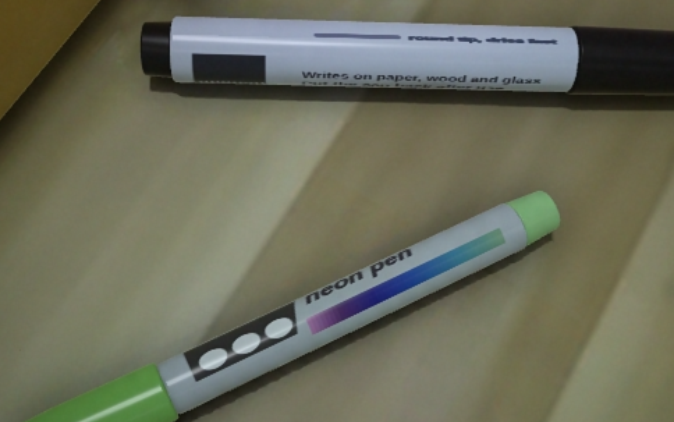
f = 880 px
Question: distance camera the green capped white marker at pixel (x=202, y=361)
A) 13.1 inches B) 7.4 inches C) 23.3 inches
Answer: B)

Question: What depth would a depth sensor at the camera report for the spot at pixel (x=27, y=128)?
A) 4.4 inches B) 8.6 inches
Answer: B)

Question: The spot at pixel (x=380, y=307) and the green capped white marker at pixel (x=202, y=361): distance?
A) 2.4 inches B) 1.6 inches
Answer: B)

